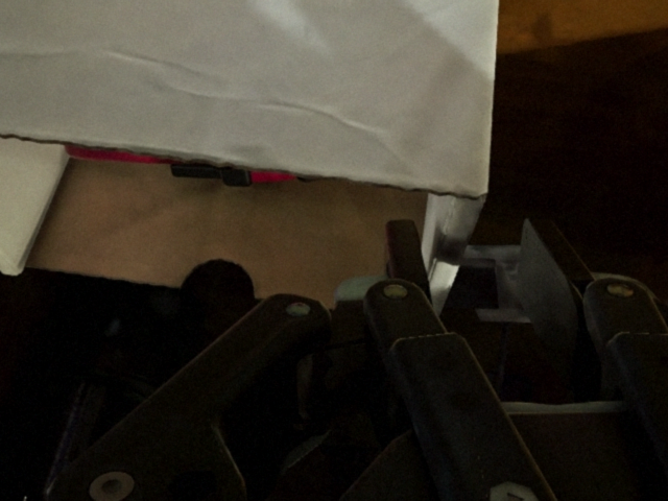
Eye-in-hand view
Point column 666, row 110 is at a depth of 8.9 inches.
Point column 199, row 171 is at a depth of 9.2 inches.
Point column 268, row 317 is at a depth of 4.6 inches.
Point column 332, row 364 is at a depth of 4.7 inches.
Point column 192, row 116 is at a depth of 6.0 inches.
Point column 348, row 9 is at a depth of 6.6 inches.
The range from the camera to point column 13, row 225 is 8.5 inches.
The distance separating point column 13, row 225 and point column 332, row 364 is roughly 5.6 inches.
